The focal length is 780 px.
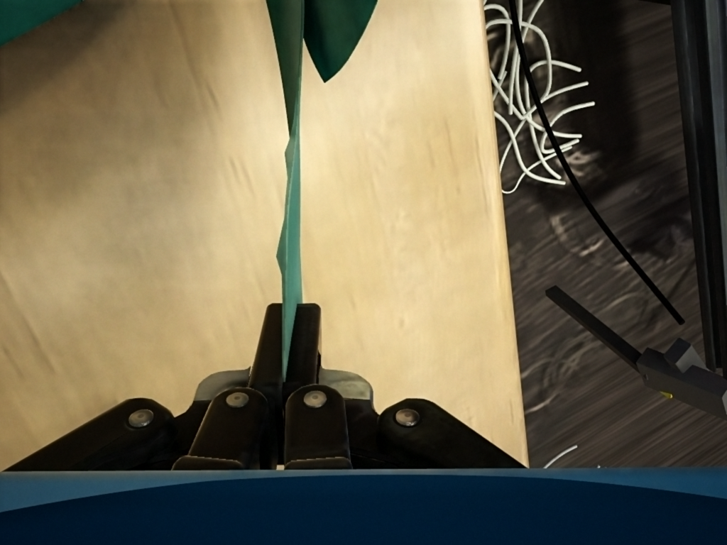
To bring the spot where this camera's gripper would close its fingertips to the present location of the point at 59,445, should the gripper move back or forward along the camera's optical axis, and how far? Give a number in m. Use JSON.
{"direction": "back", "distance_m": 0.057}

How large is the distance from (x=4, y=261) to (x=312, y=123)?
0.10 m

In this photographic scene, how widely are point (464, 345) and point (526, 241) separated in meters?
1.49

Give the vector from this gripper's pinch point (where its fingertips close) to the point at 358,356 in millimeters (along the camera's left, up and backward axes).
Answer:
(-15, -17, -97)

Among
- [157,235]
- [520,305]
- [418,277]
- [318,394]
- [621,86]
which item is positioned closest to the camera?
[318,394]

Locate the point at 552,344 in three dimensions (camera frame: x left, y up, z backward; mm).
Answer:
(-478, -182, -1957)

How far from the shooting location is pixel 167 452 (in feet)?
0.48

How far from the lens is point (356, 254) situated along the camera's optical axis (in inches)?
10.82

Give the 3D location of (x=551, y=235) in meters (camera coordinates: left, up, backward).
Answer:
(-0.436, 0.087, -1.801)

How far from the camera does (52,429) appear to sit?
244 millimetres

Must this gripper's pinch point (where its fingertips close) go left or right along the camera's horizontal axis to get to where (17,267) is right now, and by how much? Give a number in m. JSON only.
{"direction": "left", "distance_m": 0.080}

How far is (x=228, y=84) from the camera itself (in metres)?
0.23

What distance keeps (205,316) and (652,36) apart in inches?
66.98

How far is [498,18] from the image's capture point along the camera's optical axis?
1.50 m

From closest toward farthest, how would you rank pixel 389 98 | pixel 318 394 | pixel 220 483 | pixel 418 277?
pixel 220 483 < pixel 318 394 < pixel 389 98 < pixel 418 277

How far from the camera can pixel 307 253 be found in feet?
0.87

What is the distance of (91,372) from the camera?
243mm

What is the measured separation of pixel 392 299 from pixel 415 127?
0.216ft

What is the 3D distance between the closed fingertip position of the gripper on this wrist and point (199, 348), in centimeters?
7.2

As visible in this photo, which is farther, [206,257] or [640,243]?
[640,243]

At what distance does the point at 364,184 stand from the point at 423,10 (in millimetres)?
59

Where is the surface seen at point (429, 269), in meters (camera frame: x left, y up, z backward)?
(-0.025, 0.001, -0.295)

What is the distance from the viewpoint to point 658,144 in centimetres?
186.0

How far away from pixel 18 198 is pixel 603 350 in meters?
2.01

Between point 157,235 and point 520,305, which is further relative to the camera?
point 520,305

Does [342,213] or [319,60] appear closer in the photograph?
[319,60]

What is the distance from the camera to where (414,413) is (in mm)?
148
